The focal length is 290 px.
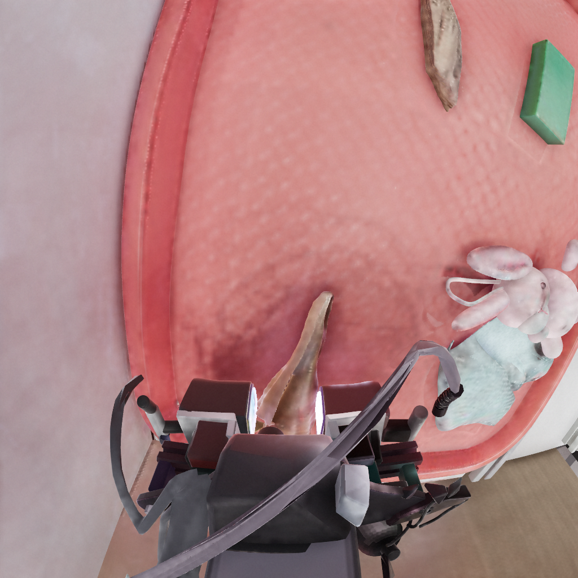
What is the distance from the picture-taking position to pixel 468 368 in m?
0.138

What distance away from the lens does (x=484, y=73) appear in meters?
0.096

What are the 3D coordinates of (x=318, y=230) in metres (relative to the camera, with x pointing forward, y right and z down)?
(0.127, 0.013, -0.026)

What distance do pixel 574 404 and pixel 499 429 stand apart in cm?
19.2

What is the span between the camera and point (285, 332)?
0.145 meters

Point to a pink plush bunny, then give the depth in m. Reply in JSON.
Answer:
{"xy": [530, 292], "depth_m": 0.107}

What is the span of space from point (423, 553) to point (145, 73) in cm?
36.2

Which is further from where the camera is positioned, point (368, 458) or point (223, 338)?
point (223, 338)

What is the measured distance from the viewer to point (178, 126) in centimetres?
10.6

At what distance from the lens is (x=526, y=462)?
238mm

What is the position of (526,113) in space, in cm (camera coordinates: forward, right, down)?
(9.5, 12.6, -9.3)

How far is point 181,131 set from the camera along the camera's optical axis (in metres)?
0.109

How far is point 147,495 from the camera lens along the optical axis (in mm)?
69

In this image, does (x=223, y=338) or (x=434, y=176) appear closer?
(x=434, y=176)

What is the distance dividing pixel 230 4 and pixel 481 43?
0.130 meters

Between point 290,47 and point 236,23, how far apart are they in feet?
0.096

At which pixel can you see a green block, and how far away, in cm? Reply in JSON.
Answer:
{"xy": [539, 105], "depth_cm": 8.7}

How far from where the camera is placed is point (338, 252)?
13.1cm

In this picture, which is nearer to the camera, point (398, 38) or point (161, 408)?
point (398, 38)
